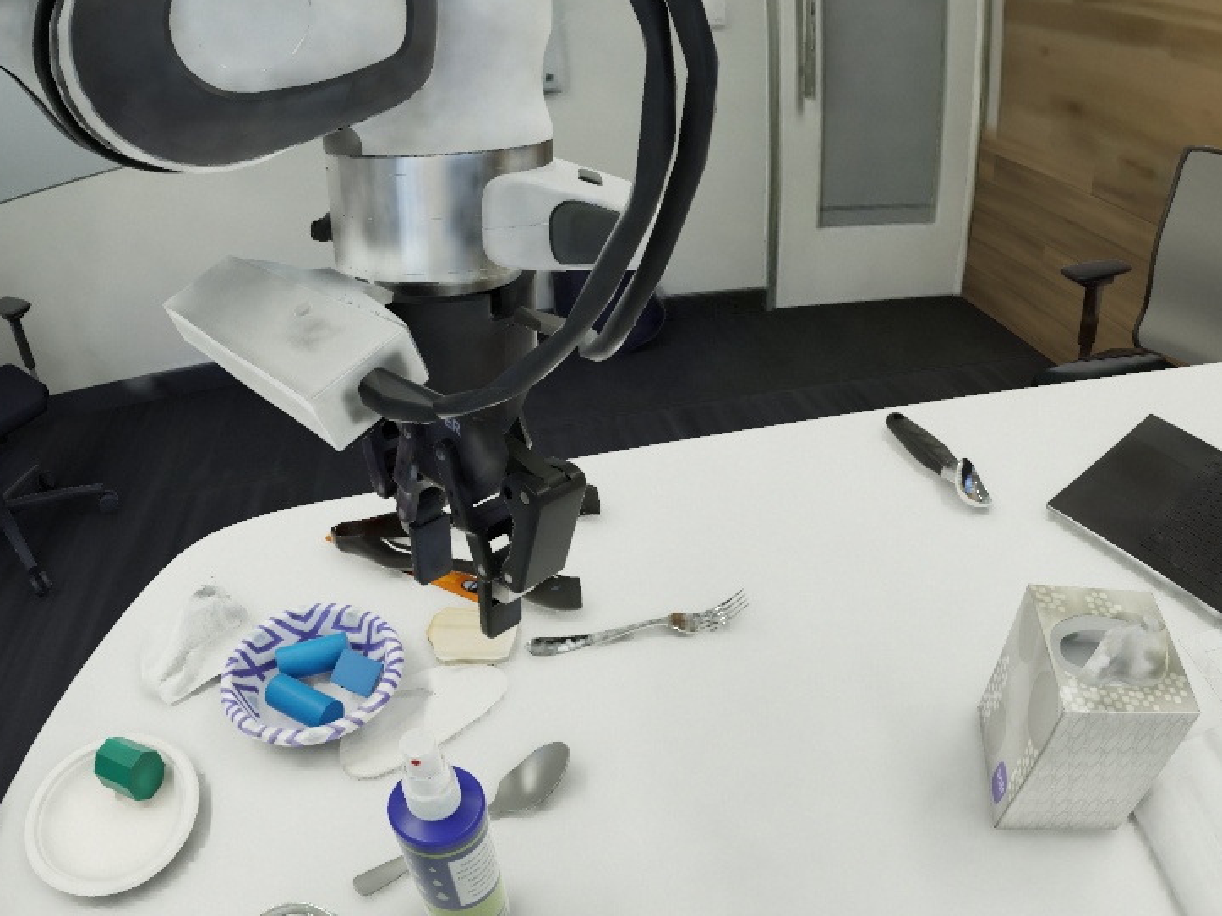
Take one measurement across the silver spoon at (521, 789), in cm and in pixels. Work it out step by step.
Physical size: about 6.8 cm
Endpoints: (495, 812), (569, 748)
Size in pixels = sqrt((569 - 495)^2 + (812 - 748)^2) = 98 px
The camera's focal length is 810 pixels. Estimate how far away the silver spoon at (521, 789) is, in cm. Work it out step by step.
Depth = focal length * physical size / size in pixels = 810 * 6.8 / 98 = 56.2 cm
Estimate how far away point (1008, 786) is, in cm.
45.6
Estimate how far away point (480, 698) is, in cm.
62.1
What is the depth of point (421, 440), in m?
0.36
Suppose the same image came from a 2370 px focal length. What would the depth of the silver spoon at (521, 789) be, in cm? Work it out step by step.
Depth = focal length * physical size / size in pixels = 2370 * 6.8 / 98 = 164.4 cm
